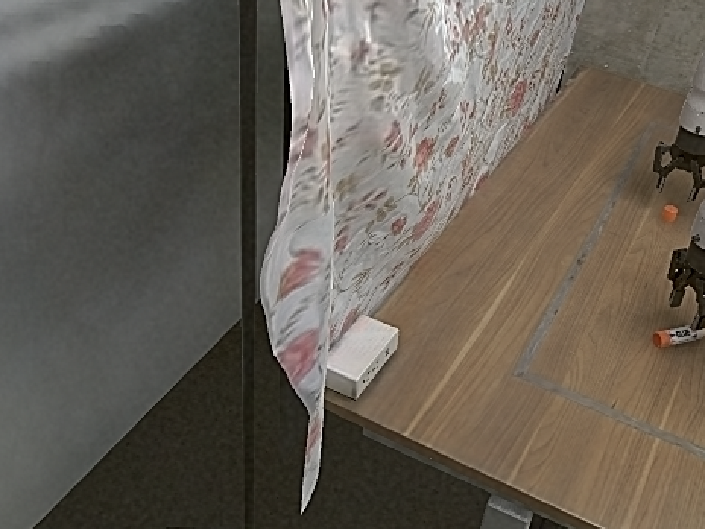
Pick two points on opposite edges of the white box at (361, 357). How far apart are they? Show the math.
Real size ~ 8.0 cm
Edges: (338, 339), (378, 371)
Size in pixels = sqrt((378 - 338)**2 + (371 - 339)**2) = 51 px
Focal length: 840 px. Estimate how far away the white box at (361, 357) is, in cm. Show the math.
Distance from the camera = focal length * real size / size in pixels = 840 * 8.0 / 51 = 131.8 cm
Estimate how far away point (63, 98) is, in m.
1.682
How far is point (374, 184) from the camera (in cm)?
114.7
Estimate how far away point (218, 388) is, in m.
2.449
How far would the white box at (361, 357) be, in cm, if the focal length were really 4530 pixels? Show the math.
Distance from the camera = focal length * real size / size in pixels = 4530 * 8.0 / 51 = 710.6 cm
